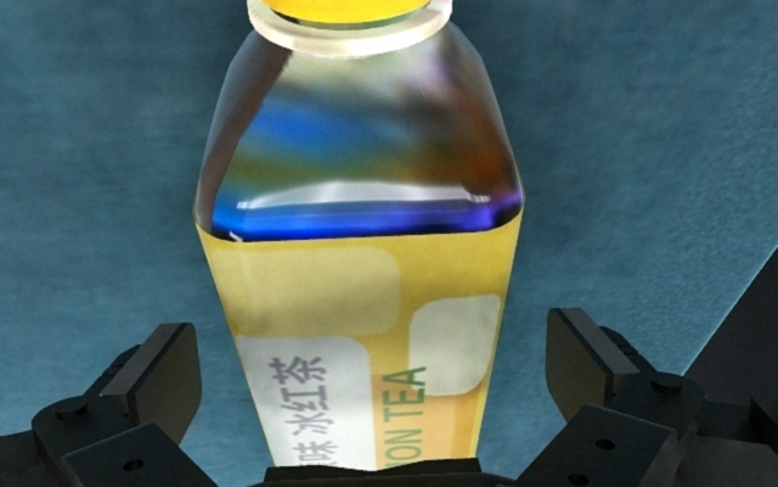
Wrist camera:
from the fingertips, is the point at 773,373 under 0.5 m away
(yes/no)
yes
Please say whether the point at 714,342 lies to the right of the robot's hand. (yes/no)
yes
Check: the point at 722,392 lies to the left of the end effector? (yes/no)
no
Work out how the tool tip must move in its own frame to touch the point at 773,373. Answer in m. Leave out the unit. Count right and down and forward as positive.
0.182, 0.064, 0.102
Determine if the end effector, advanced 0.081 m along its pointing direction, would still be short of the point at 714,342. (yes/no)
yes
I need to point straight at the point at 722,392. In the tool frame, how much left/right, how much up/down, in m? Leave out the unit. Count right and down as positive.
0.178, 0.089
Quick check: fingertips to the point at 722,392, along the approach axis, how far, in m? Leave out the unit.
0.130
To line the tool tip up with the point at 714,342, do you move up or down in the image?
down
